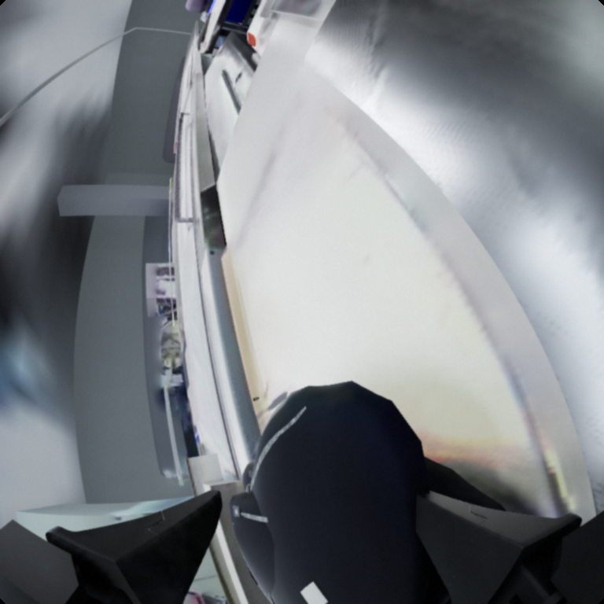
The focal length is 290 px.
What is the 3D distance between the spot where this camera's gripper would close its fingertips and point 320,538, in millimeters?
53

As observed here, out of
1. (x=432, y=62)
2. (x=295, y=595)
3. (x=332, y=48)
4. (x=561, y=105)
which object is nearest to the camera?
(x=561, y=105)

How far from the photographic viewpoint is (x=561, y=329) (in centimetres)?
8.4

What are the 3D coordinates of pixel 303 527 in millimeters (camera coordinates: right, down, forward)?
(1, 141, 145)

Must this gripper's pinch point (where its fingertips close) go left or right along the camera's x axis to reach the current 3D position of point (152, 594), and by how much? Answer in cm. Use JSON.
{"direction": "left", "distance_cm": 4.9}

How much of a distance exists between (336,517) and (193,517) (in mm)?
82

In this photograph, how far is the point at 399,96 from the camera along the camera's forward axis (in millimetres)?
148

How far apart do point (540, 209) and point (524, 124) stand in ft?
0.134

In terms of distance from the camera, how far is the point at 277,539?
0.168m

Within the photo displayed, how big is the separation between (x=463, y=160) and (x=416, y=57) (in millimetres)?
85

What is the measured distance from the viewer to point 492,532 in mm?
52

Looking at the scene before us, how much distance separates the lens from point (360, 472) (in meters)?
0.122

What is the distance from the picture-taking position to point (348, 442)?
136 millimetres

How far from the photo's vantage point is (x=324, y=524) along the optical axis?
13.1cm

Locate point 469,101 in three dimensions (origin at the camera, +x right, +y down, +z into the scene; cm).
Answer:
(8.6, -10.4, 10.8)

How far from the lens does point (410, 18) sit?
4.85 inches

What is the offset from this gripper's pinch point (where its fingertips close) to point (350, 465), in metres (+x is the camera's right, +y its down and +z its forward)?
(0.018, -0.007, 0.019)

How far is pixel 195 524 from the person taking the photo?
0.261 ft

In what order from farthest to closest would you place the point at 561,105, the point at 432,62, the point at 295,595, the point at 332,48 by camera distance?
the point at 332,48, the point at 295,595, the point at 432,62, the point at 561,105

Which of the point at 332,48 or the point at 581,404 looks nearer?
the point at 581,404

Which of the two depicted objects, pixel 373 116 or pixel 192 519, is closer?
pixel 192 519

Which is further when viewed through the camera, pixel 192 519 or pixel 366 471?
pixel 366 471

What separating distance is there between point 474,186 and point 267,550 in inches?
11.60

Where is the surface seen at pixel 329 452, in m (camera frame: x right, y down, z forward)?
(0.015, 0.082, 0.144)

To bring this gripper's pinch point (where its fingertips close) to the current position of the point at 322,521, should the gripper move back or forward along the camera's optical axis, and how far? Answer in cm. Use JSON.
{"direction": "forward", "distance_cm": 2.3}

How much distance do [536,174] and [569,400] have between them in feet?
0.312

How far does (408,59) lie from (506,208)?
123 mm
